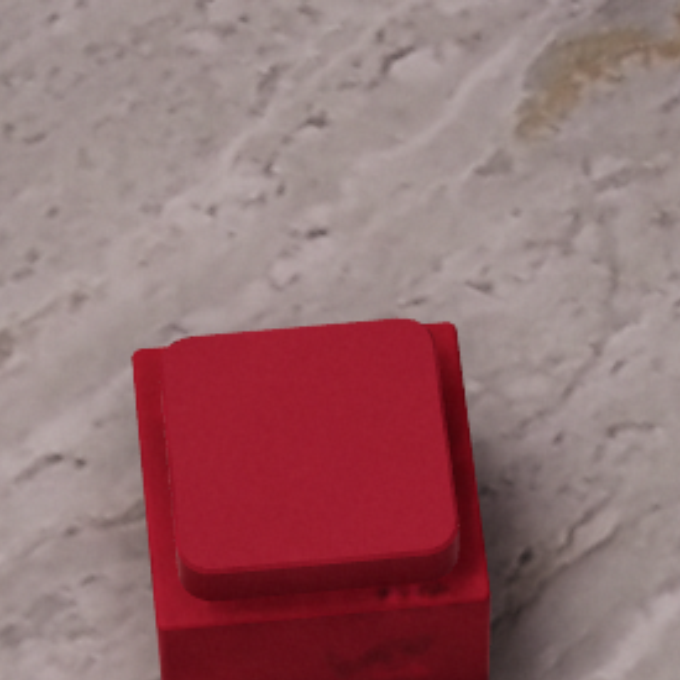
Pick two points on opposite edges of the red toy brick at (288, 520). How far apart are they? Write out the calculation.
Real size ≈ 3.2 cm
Opposite edges: (148, 534), (479, 503)
Size in pixels = √((479 - 148)² + (534 - 503)²) = 332 px
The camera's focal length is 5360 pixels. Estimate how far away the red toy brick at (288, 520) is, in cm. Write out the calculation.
Distance = focal length × real size / size in pixels = 5360 × 3.2 / 332 = 51.7 cm
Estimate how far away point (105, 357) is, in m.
0.542
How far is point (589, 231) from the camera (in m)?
0.550
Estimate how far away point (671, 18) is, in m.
0.565
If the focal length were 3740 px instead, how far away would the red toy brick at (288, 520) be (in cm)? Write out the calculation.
Distance = focal length × real size / size in pixels = 3740 × 3.2 / 332 = 36.0 cm
